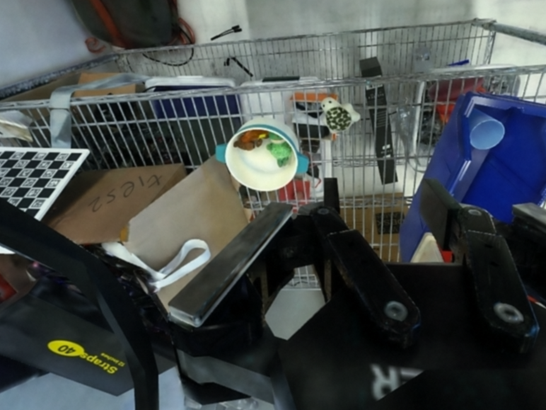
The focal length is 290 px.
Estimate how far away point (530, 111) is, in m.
0.416
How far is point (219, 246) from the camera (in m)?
0.576
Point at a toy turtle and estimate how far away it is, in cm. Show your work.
Location: (335, 119)
Edge pixels: (324, 99), (349, 128)
Size in pixels = √((349 − 324)² + (128 − 99)²) = 38 px
Actual size ≈ 6.4 cm
Distance = focal length × actual size ÷ size in pixels = 290 × 6.4 ÷ 38 = 48.8 cm
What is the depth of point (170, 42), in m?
1.101
